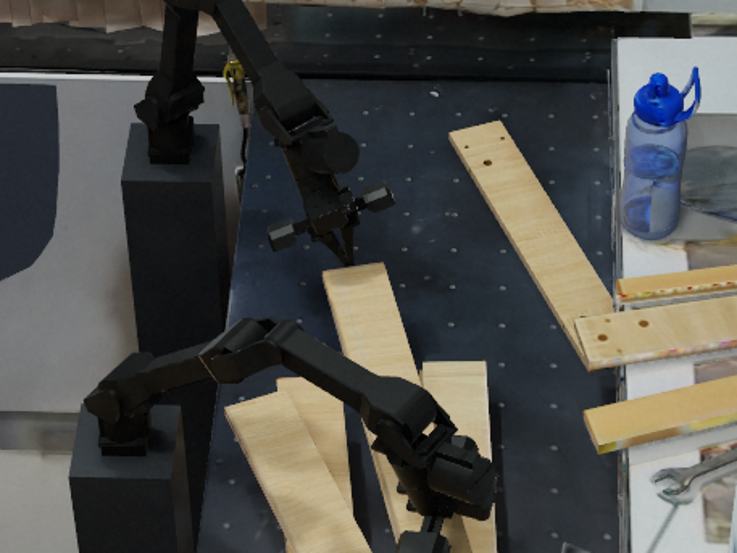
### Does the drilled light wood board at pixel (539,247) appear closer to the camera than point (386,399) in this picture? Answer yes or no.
no

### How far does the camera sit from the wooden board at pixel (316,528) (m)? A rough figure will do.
I'd say 3.3 meters.

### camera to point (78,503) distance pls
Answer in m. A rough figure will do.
It's 3.5 meters away.

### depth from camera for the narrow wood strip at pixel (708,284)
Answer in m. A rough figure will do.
3.7 meters or so.

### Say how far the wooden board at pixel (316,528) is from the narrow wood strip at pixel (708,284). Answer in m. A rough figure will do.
They're about 0.7 meters apart.

